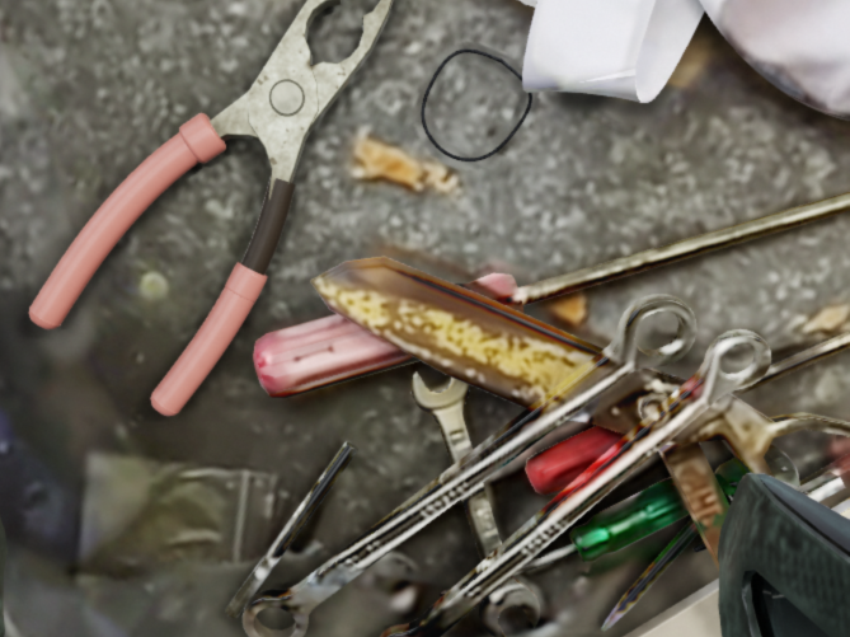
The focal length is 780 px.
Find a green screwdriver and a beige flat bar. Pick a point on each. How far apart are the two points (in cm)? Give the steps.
Green screwdriver: at (644, 504), depth ≈ 33.3 cm
Beige flat bar: at (679, 627), depth ≈ 34.9 cm
Difference across the image ≈ 6.1 cm
Depth difference = 34.9 - 33.3 = 1.6 cm
Straight-line distance = √(difference across the image² + depth difference²) = √(6.1² + 1.6²) = 6.3 cm
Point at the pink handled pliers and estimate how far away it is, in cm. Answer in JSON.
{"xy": [291, 88], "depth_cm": 31.1}
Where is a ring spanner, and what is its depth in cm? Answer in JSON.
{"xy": [620, 455], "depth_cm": 30.6}
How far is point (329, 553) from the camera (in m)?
0.354
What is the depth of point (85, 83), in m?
0.324
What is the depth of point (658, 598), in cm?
35.7
